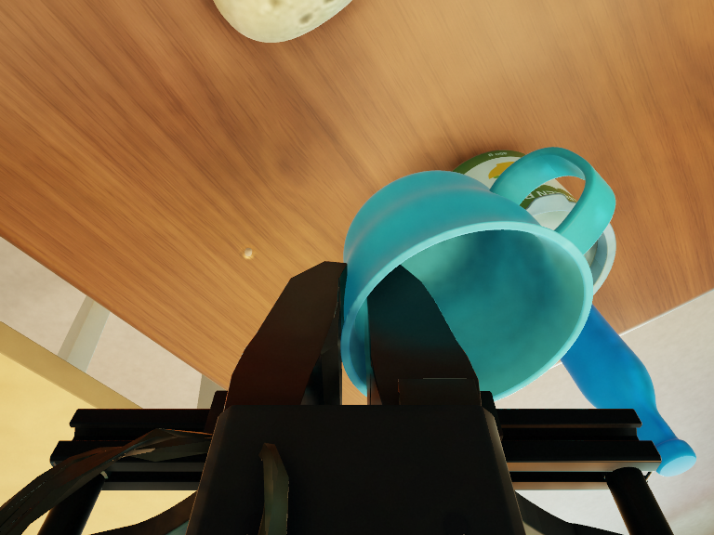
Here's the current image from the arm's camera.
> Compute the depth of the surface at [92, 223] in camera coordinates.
The surface at [92, 223] has a depth from the camera of 0.212 meters.
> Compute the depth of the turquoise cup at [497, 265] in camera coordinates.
The turquoise cup at [497, 265] has a depth from the camera of 0.138 meters.
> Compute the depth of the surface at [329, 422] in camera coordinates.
The surface at [329, 422] has a depth from the camera of 0.045 meters.
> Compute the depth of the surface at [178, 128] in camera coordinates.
The surface at [178, 128] has a depth from the camera of 0.194 meters.
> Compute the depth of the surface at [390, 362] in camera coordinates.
The surface at [390, 362] has a depth from the camera of 0.085 meters.
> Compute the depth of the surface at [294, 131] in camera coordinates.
The surface at [294, 131] has a depth from the camera of 0.202 meters.
